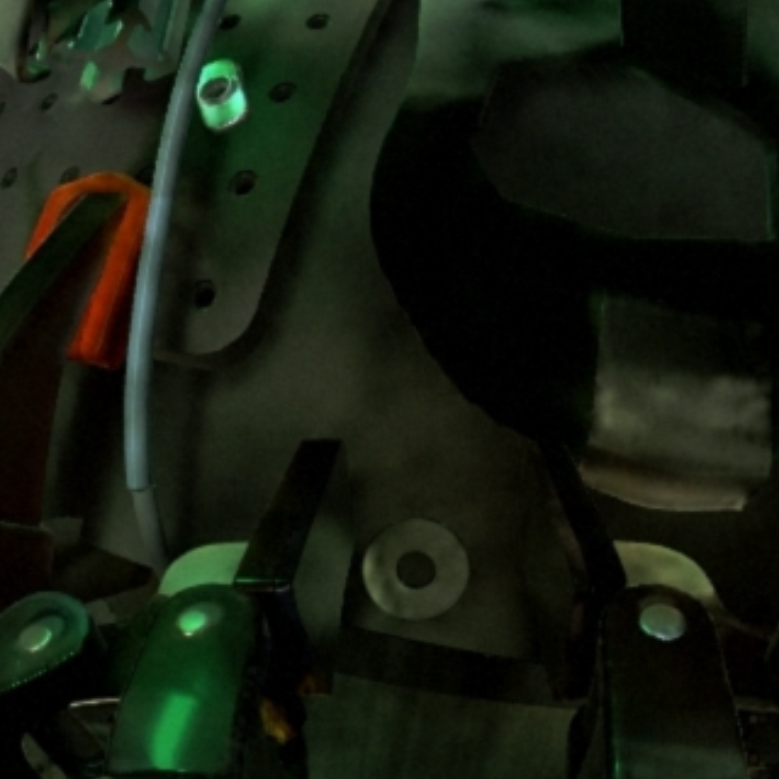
- Would the washer go between two walls 0.03 m apart?
(A) No
(B) Yes
- B
- Range to the small metal fastener?
(A) 0.027 m
(B) 0.052 m
(C) 0.099 m
(D) 0.190 m
- C
- Based on this photo, what's the distance between the small metal fastener seen at (x=220, y=74) and the washer seen at (x=373, y=573)?
(A) 0.116 m
(B) 0.241 m
(C) 0.500 m
(D) 0.056 m
- A
